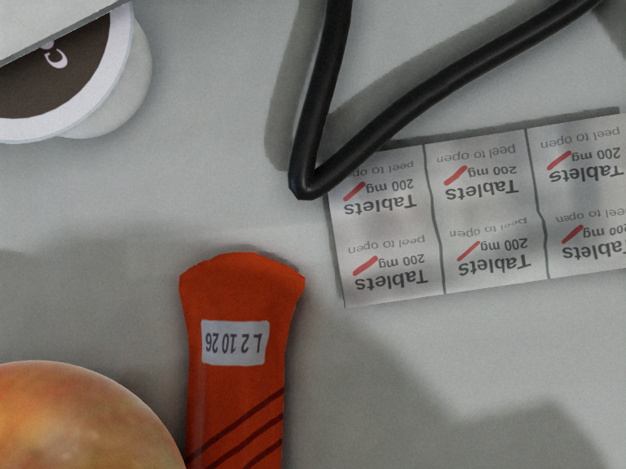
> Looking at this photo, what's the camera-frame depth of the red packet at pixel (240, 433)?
Roughly 0.256m.
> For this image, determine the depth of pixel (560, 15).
Roughly 0.255m.
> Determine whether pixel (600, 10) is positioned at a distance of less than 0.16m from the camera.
Nope.
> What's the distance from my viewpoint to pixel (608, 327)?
Roughly 0.261m.
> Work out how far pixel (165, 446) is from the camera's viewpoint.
Roughly 0.232m.
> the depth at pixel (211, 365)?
Roughly 0.258m.
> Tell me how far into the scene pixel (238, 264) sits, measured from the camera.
Roughly 0.267m.
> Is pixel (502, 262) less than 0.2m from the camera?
Nope.
